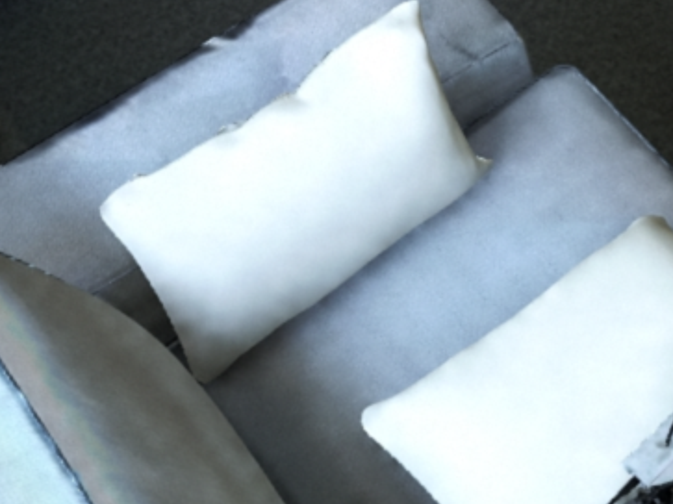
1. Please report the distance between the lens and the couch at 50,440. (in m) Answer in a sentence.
Its depth is about 2.26 metres.
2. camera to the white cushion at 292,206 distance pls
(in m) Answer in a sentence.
Its depth is about 2.65 metres.
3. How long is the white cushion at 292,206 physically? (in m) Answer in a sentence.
I'd put the white cushion at 292,206 at 0.39 metres.
